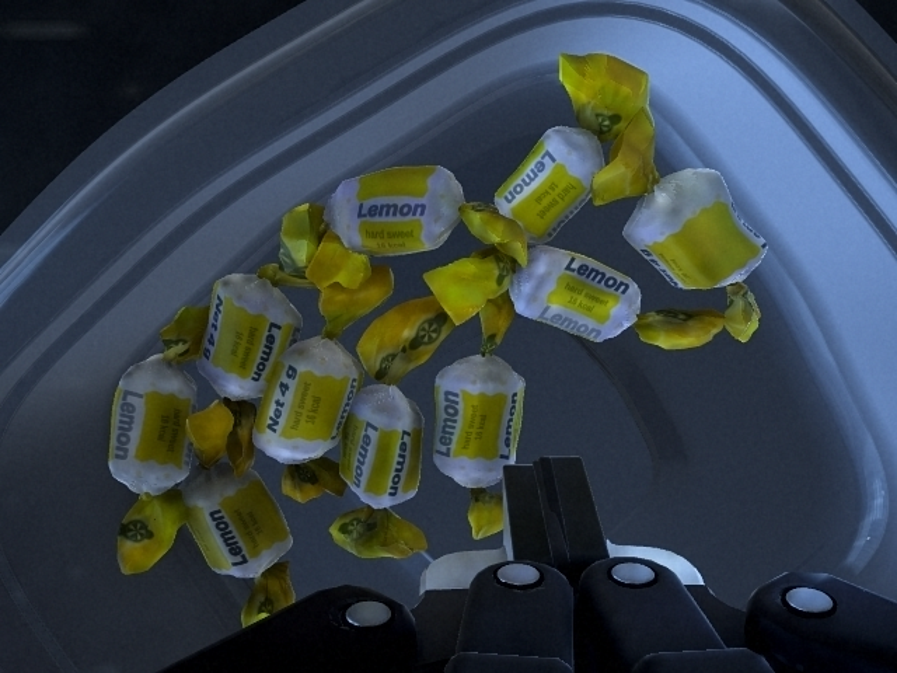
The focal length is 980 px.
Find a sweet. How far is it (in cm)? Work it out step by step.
Position in the image: (478, 401)
Edge pixels: (436, 412), (522, 414)
Size in pixels = √((522 − 436)² + (414 − 412)²) = 86 px
Actual size ≈ 1.7 cm
Depth = focal length × actual size / size in pixels = 980 × 1.7 / 86 = 19.4 cm
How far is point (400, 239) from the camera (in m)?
0.177
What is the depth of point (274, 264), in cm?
18.3
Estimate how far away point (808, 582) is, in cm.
10.9
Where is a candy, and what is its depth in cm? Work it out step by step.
Position in the image: (690, 253)
Edge pixels: (653, 265), (728, 190)
Size in pixels = √((728 − 653)² + (265 − 190)²) = 106 px
Actual size ≈ 1.9 cm
Depth = focal length × actual size / size in pixels = 980 × 1.9 / 106 = 17.6 cm
